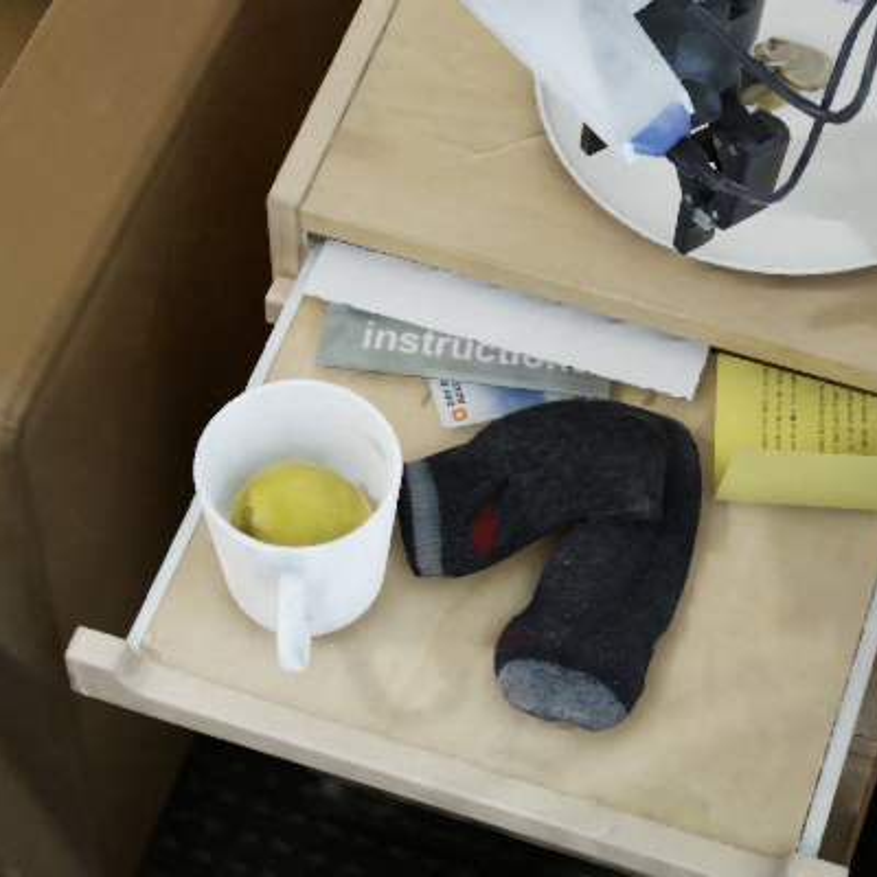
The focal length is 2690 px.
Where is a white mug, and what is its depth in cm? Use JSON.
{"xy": [288, 606], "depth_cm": 121.7}
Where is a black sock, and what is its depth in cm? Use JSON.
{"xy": [575, 450], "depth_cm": 133.1}
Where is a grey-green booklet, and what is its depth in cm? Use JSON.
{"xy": [347, 340], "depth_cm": 140.7}
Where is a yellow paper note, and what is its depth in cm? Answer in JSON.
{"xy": [836, 457], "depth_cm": 132.5}
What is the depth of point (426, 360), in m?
1.400
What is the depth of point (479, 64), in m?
1.469
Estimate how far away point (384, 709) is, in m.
1.294
